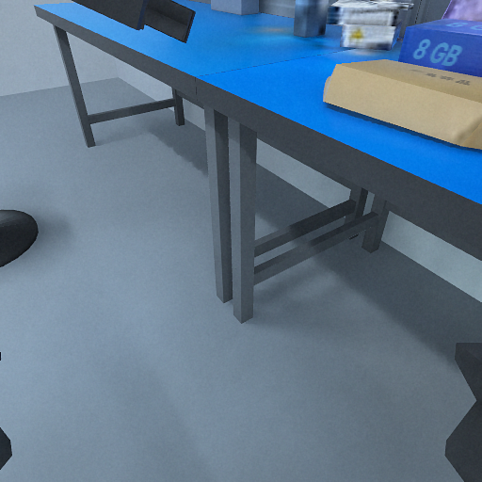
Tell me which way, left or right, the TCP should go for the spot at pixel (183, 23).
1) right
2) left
2) left
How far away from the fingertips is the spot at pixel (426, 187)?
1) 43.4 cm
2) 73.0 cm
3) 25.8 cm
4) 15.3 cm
1) 43.4 cm
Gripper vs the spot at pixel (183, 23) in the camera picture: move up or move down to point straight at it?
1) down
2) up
2) up
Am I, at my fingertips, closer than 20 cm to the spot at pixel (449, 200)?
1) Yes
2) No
2) No
